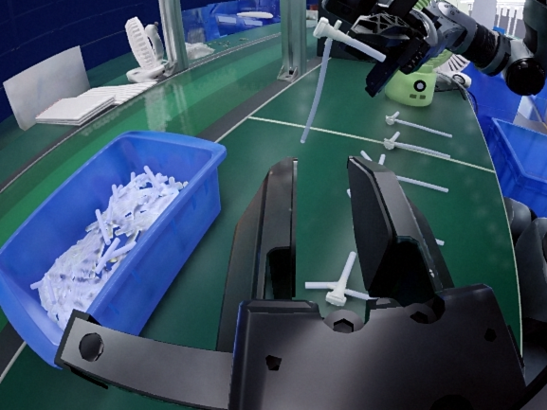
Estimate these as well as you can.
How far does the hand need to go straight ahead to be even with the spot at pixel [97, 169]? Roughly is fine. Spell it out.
eight centimetres
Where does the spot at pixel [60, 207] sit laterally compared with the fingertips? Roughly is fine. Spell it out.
left: twenty-two centimetres
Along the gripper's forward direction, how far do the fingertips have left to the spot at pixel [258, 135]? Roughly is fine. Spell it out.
twenty-two centimetres
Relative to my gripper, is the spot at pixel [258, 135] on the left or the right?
left
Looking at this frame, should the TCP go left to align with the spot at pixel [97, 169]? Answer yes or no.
yes
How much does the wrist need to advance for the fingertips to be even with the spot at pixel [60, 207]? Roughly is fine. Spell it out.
three centimetres
